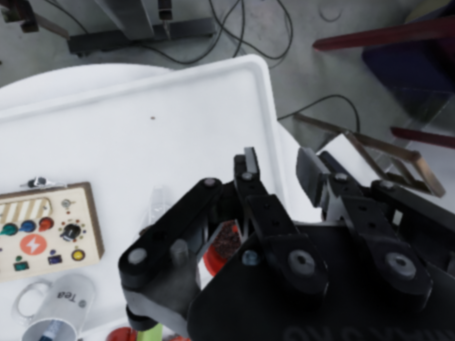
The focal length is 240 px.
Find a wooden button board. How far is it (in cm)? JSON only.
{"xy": [71, 215], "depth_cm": 42.1}
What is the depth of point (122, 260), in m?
0.073
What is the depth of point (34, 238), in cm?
41.7
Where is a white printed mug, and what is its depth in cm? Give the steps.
Location: (59, 300)
Edges: (15, 299), (82, 325)
Size in the image = sqrt((82 - 15)**2 + (325 - 299)**2) = 72 px
Real size ~ 11.8 cm
Distance = focal length * real size / size in the image = 240 * 11.8 / 72 = 39.3 cm
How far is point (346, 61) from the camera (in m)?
1.284
